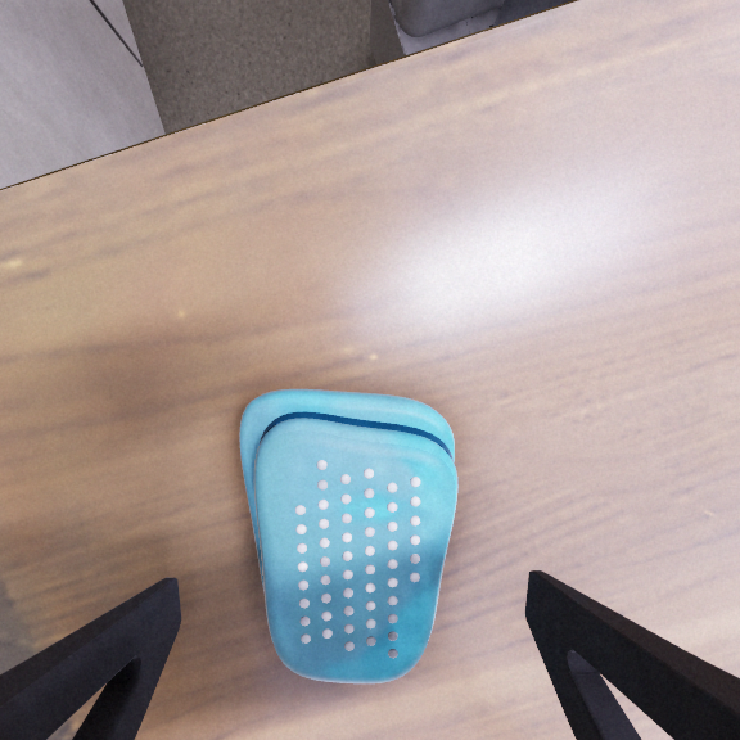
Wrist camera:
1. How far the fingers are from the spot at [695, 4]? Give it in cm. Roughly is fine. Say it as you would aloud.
Twenty centimetres.
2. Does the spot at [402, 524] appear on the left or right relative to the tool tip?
Right.
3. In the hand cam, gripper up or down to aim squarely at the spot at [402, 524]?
Up.
